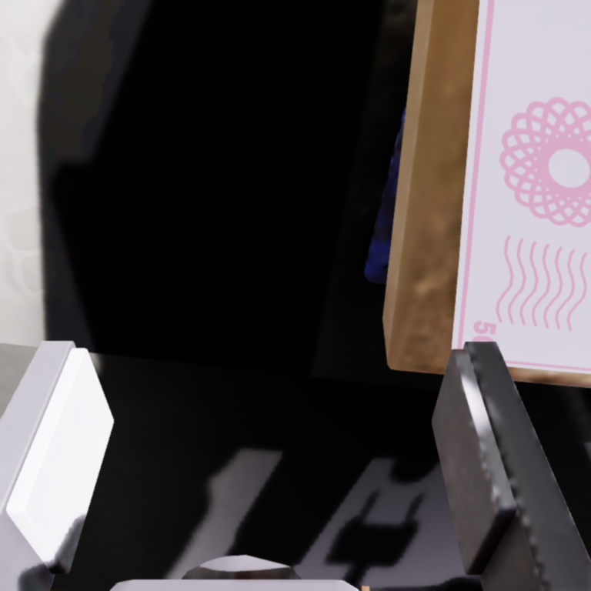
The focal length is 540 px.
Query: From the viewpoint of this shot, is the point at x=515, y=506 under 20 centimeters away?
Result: Yes
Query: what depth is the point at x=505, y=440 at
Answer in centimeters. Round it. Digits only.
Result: 10
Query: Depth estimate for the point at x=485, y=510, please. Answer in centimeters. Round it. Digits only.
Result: 10
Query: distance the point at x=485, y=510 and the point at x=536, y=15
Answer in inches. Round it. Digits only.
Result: 5
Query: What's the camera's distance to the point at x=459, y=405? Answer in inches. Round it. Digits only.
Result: 4
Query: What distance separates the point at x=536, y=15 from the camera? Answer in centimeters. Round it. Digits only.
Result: 15
